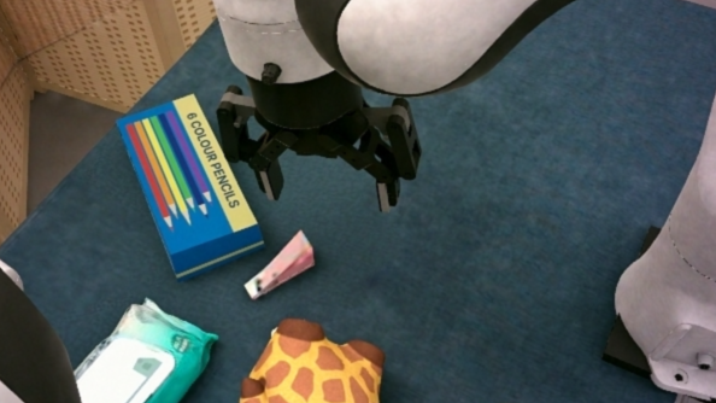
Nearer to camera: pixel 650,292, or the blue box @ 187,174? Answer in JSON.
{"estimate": "pixel 650,292"}
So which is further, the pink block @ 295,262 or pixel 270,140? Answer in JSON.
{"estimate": "pink block @ 295,262"}
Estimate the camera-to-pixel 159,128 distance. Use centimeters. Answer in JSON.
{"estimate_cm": 94.7}
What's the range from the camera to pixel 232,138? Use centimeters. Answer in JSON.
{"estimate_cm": 60.1}
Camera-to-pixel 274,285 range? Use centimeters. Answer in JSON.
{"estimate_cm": 87.2}
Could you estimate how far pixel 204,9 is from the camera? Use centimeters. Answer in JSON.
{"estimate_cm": 171.1}
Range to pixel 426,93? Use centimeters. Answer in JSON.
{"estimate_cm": 38.0}
